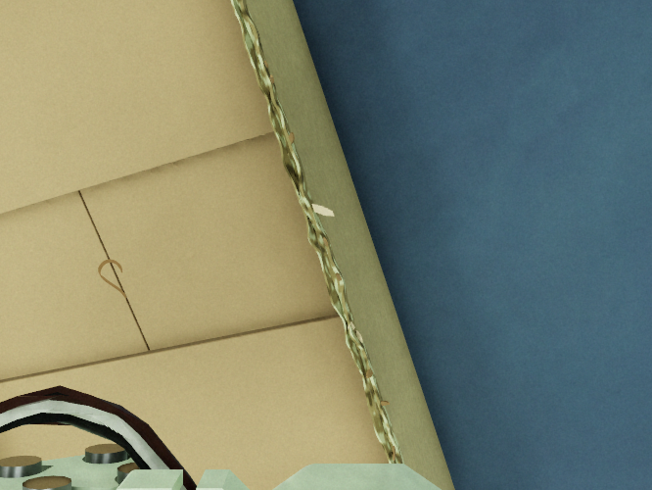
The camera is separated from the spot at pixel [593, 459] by 24.3 cm.
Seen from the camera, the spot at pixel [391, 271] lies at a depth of 24.3 cm.
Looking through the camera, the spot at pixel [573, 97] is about 21.1 cm away.
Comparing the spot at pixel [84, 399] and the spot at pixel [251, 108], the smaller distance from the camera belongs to the spot at pixel [84, 399].
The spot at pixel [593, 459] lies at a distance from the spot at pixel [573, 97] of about 10.0 cm.
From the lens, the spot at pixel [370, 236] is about 24.0 cm away.
